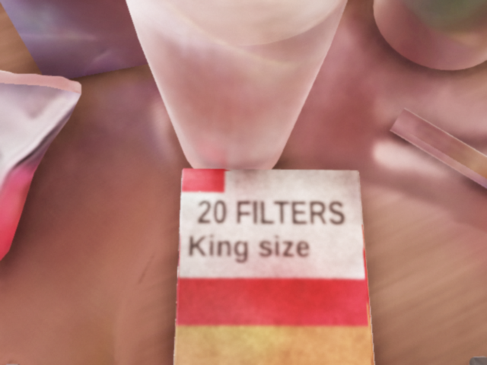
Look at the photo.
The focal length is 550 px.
Is the thin brownish cylinder seen at 423,136 left or right of the robot hand?
Right.
Is the surface at 300,204 left or right of the robot hand?
Right.
Is the surface at 24,184 left or right of the robot hand?
Left.
